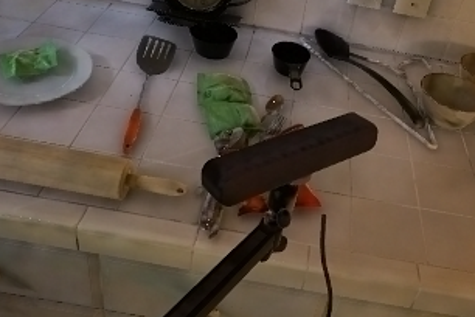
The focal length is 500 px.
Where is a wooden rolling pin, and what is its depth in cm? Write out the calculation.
Position in the image: (22, 156)
Edge pixels: (37, 184), (44, 144)
Apparent size = √((44 − 37)² + (184 − 144)²) = 41 px
Actual size ≈ 5.4 cm
Distance = focal length × actual size / apparent size = 500 × 5.4 / 41 = 65.9 cm
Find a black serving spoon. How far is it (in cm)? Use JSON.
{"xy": [322, 36], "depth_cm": 115.7}
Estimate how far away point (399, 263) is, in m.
0.708
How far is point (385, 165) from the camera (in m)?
0.870
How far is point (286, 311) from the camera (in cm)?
75.5
